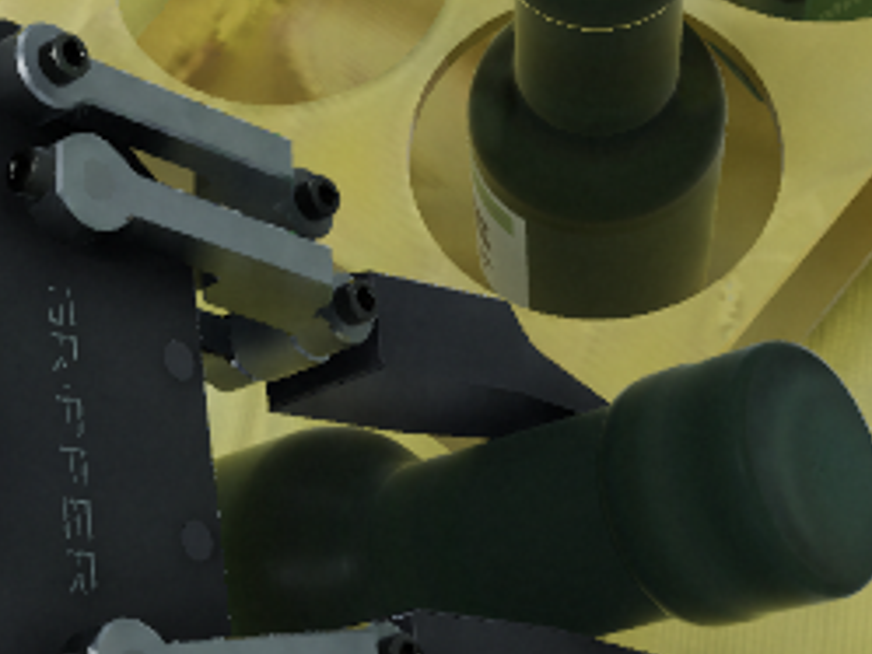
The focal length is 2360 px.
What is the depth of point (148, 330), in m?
0.26
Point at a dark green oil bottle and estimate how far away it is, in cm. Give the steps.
Pixel: (635, 113)
Opposite edges: (480, 59), (713, 59)
Apparent span = 713 - 480 = 233 px
True span ~ 4.1 cm
Depth = focal length * true span / apparent span = 2360 * 4.1 / 233 = 41.5 cm
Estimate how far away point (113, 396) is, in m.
0.25
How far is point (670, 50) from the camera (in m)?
0.40
